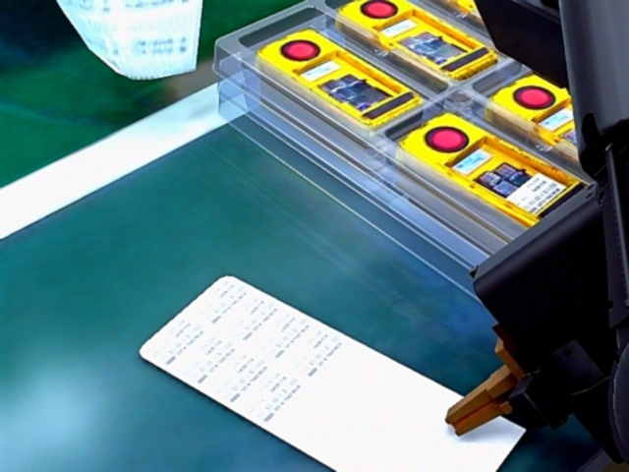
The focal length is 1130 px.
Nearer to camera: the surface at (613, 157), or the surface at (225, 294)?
The surface at (613, 157).

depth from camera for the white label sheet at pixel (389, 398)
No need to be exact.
0.72 m.

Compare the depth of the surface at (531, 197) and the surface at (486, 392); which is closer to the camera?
The surface at (486, 392).

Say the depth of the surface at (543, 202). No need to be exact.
0.79 m.

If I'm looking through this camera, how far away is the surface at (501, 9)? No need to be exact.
0.71 m.

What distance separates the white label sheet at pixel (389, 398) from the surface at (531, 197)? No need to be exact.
0.18 m.

